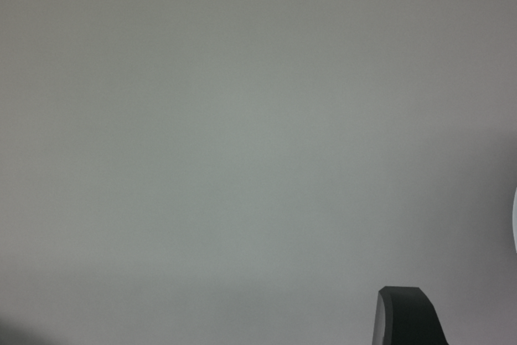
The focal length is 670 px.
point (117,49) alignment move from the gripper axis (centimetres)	10.2 left, 1.7 up
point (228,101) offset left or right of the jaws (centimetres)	5.7 left
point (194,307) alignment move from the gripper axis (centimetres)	6.9 left, 7.5 down
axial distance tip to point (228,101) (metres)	0.153
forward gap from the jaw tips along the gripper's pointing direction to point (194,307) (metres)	0.119
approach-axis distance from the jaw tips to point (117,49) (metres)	0.161
